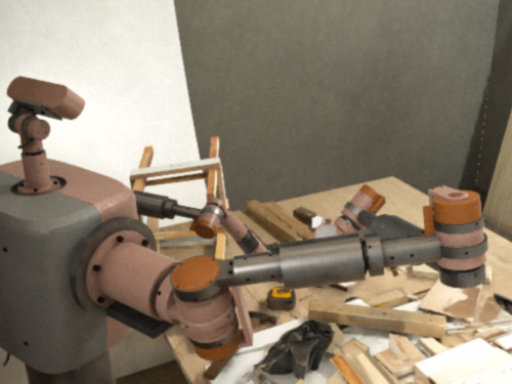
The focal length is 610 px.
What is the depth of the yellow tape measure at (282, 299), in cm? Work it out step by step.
True size ≈ 8.3 cm
Opposite edges: (266, 299), (295, 299)
Size in the image = 295 - 266 = 29 px
Distance from the camera = focal length · true size / size in the image = 610 · 8.3 / 29 = 174.6 cm
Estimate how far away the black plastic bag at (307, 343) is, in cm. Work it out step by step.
True size ≈ 17.9 cm
Opposite edges: (278, 374), (327, 323)
Size in the image = √((327 - 278)² + (374 - 323)²) = 71 px
Distance from the camera = focal length · true size / size in the image = 610 · 17.9 / 71 = 153.8 cm
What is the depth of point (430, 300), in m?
1.73
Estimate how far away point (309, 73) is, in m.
3.41
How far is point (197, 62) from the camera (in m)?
3.09
